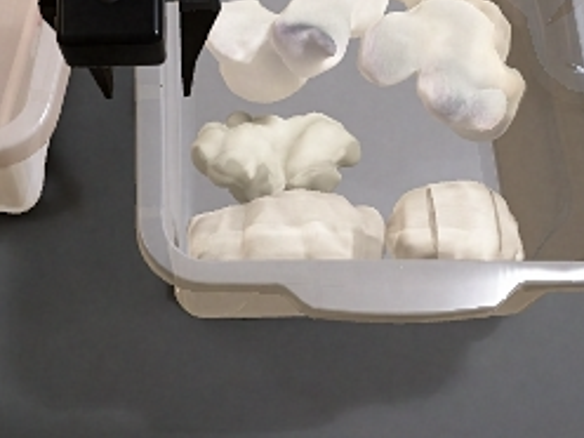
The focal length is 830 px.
Is point (191, 24) more in the foreground than point (3, 340)? (yes/no)
Yes
At what distance from the camera does point (486, 57) appear?
Approximately 0.552 metres.
dist point (3, 340) to point (213, 253)?
I'd say 0.141 metres.
Point (307, 347) is how far from the camera?
About 0.530 metres.
What distance separates point (12, 410) from point (472, 48)?
It comes to 0.368 metres.
